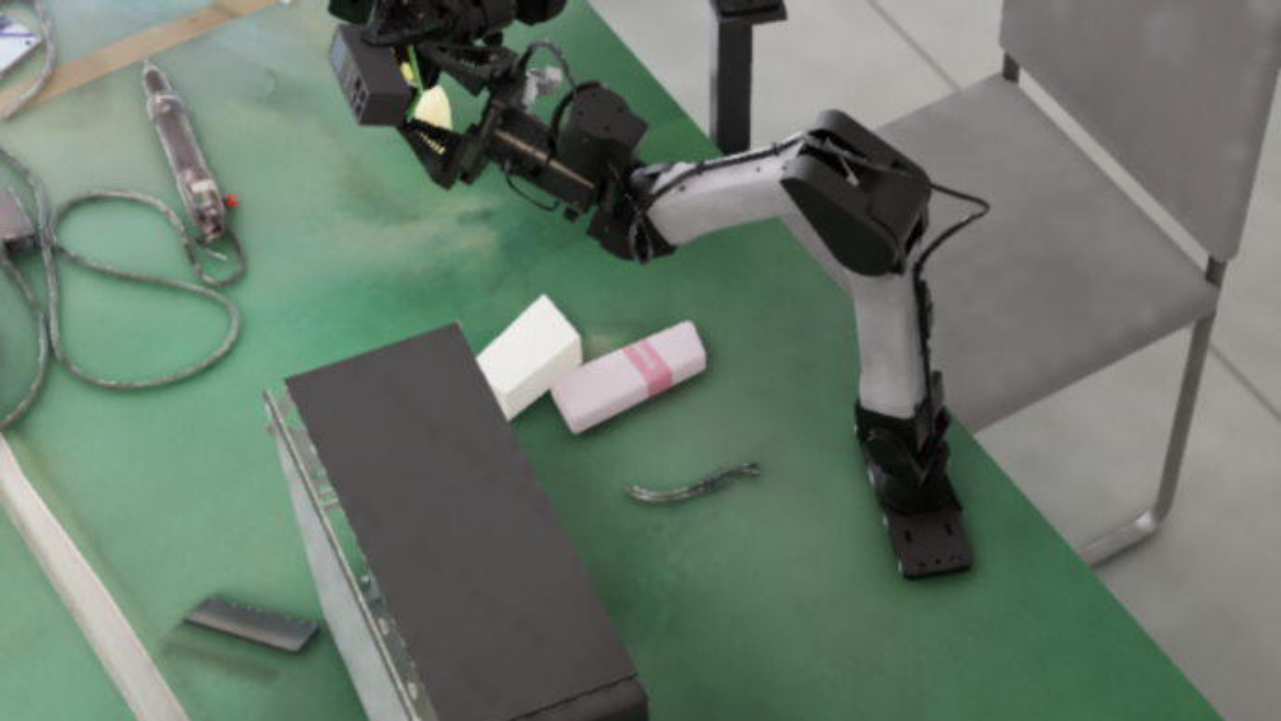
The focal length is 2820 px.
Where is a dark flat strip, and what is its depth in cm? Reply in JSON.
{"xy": [280, 638], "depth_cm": 266.4}
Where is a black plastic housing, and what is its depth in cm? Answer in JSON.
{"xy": [360, 71], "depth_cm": 260.4}
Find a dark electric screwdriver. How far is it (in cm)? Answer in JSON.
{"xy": [172, 120], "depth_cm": 306.2}
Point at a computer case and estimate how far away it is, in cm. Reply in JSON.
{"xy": [524, 673], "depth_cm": 221.8}
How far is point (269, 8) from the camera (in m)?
3.219
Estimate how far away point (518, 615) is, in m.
2.253
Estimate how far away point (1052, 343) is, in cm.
323.6
